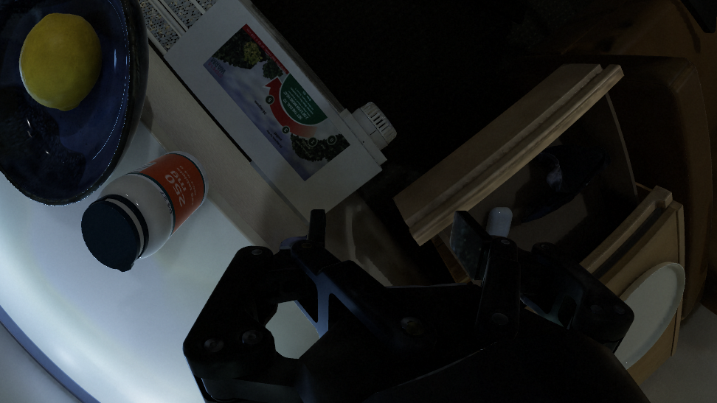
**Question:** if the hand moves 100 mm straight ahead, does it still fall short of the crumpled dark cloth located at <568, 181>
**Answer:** yep

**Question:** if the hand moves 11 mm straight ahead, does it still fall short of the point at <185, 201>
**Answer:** yep

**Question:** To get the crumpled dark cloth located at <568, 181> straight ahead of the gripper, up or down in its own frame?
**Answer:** down

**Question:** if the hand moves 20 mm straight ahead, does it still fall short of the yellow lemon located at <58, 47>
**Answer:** nope

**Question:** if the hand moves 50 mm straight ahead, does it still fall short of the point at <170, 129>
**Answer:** yep

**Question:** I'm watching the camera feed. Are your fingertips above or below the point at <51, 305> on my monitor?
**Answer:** above

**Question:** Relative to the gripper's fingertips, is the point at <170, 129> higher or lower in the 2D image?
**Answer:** higher

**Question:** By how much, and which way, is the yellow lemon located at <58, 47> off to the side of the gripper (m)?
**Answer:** left: 0.21 m

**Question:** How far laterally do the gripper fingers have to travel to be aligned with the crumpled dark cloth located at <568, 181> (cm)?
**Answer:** right: 33 cm

